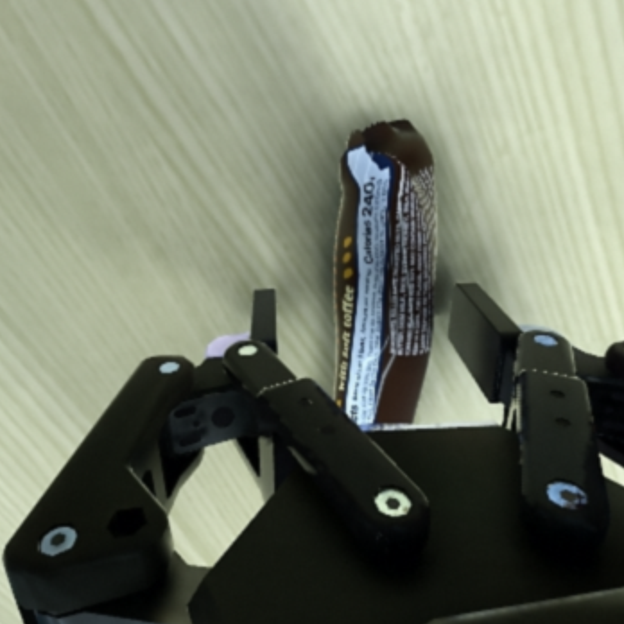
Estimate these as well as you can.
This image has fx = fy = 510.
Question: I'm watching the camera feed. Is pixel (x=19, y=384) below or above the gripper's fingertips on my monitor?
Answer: In the image, pixel (x=19, y=384) is below the gripper's fingertips.

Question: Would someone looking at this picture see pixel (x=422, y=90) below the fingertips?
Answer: No.

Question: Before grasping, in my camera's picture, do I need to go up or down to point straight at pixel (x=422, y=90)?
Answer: Up, toward pixel (x=422, y=90).

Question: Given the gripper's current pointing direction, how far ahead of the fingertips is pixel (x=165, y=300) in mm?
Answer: 8mm.

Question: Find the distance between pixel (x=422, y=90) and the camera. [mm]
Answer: I'd say 152mm.

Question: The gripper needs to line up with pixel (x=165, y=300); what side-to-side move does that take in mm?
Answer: Just about 67mm left.

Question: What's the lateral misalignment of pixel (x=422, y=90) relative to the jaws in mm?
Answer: It's 15mm right.

